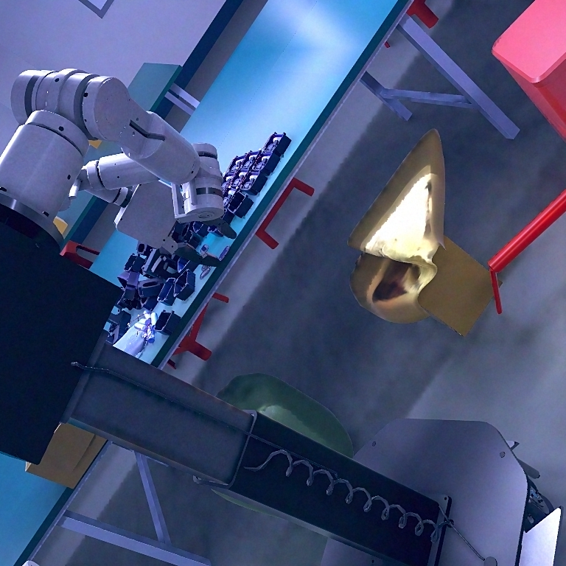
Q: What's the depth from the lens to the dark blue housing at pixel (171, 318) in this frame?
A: 5.7 ft
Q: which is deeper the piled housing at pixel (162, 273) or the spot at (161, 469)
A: the spot at (161, 469)
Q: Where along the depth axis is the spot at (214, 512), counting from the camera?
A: 8.2 ft
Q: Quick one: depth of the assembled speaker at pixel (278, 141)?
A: 5.8 ft
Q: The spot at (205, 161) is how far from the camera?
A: 4.5 ft
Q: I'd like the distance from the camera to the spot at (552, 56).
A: 5.1 ft
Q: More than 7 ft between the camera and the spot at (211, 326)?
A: yes
